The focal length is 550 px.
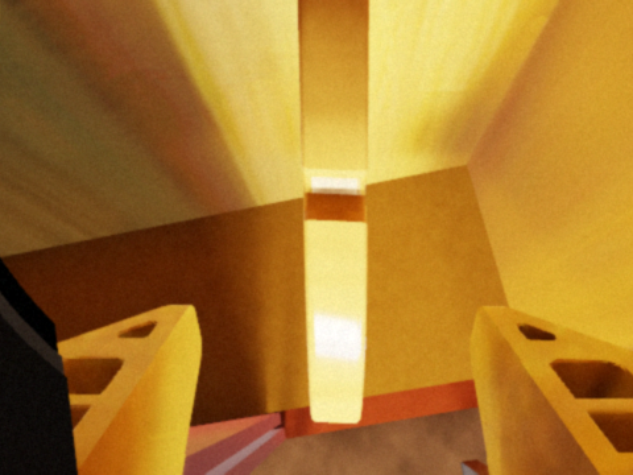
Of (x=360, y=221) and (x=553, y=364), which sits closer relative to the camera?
(x=553, y=364)

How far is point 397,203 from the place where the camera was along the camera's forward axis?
1.244 metres

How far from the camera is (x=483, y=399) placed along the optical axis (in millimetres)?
104

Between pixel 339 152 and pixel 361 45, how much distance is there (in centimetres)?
2.2

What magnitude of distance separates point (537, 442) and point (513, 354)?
1.4 centimetres

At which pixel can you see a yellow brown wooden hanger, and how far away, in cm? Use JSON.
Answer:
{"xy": [336, 250], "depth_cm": 12.3}

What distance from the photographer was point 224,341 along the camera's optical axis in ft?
3.887

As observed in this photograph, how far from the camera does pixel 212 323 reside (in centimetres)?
119.5

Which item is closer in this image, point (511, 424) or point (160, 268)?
point (511, 424)

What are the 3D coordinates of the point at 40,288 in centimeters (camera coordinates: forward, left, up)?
(123.5, 61.4, -11.3)

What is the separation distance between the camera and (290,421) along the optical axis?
4.953 feet

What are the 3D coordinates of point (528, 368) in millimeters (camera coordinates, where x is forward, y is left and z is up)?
(81, -32, -20)

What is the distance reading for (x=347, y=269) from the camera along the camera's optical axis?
12.4 centimetres

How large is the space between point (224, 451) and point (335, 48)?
0.792 metres

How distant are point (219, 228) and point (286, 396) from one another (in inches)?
15.70

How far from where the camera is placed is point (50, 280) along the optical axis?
1238 millimetres

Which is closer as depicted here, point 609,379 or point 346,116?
point 609,379

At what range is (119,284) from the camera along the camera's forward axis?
1228 millimetres
